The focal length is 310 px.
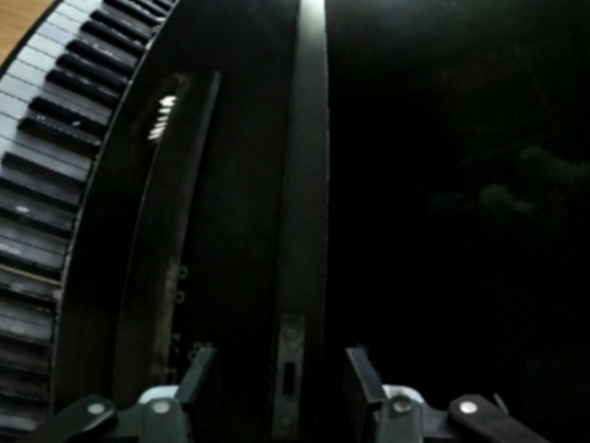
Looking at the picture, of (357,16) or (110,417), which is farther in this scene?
(357,16)

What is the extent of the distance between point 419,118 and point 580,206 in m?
0.12

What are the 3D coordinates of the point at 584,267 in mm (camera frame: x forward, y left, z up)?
(96, -132, -19)

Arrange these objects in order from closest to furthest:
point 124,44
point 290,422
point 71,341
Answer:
point 290,422, point 71,341, point 124,44

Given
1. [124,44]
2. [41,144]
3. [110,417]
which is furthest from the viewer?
[124,44]

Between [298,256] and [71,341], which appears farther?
[71,341]

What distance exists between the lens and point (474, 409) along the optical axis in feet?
0.21

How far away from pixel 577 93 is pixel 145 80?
1.111 feet

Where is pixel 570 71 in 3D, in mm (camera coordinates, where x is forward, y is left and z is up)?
(114, -163, 89)

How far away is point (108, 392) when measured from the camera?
15.5 centimetres

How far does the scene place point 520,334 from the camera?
0.361 feet

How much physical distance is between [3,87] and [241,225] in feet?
1.02

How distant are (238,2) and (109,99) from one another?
0.19 meters

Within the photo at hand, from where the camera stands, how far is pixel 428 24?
0.20 m

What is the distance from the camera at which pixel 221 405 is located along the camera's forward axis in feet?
0.52

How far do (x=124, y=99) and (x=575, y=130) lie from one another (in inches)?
13.39

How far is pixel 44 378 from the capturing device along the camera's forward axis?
186mm

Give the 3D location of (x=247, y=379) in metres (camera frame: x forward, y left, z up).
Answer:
(0.164, 0.027, -0.093)

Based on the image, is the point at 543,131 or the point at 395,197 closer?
the point at 543,131

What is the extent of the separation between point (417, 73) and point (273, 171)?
0.433ft

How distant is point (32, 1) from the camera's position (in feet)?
2.43

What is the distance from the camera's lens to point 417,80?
0.20 m

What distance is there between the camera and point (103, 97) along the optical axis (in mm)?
286
